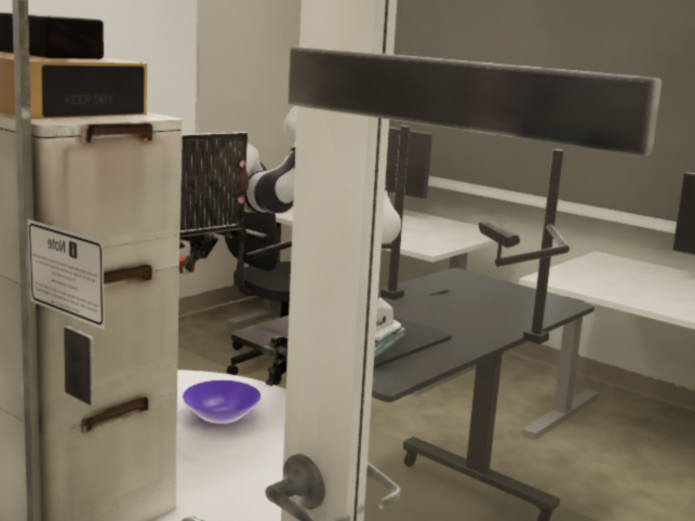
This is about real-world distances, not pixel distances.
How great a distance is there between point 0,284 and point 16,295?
5.4cm

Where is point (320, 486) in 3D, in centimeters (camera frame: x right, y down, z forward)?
(-4.4, 37.2, 147.7)

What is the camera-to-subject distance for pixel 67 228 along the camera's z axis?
1546mm

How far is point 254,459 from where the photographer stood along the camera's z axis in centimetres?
212.1

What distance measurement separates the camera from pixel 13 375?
5.417 feet

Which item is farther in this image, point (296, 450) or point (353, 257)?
point (296, 450)

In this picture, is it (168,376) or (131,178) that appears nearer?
(131,178)

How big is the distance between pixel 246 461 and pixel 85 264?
863mm

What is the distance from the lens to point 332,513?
1482mm

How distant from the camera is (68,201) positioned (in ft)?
5.04

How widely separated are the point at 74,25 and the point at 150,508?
3.161 feet

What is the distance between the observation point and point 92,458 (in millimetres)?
1698

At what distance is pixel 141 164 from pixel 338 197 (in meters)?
0.46

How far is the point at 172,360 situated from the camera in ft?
5.89

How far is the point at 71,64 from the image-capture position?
1.58 metres

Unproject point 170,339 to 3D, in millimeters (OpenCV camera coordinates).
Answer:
(-351, 157, 1779)

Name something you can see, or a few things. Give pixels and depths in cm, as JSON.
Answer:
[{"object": "purple dish", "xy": [210, 400], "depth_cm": 239.3}, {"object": "cardboard box", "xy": [95, 95], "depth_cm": 163.5}]
